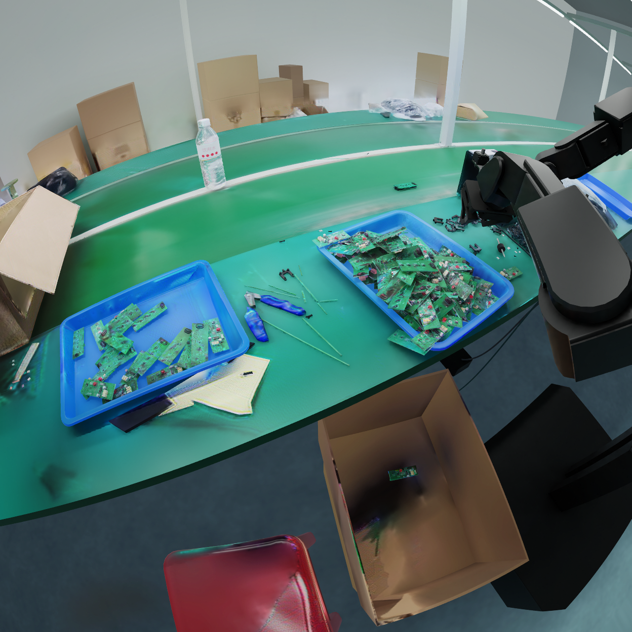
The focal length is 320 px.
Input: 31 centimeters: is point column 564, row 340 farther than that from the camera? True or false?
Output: false
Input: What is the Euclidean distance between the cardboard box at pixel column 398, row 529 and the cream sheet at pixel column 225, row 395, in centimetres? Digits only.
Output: 53.7
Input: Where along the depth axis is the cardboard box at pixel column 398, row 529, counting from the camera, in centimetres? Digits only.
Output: 63.0
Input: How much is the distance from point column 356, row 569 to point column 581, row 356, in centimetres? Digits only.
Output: 53.3
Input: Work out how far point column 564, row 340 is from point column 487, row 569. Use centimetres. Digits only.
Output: 54.5
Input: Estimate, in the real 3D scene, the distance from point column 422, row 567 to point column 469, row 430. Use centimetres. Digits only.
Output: 35.0
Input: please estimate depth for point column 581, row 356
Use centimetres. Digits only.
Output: 19.8
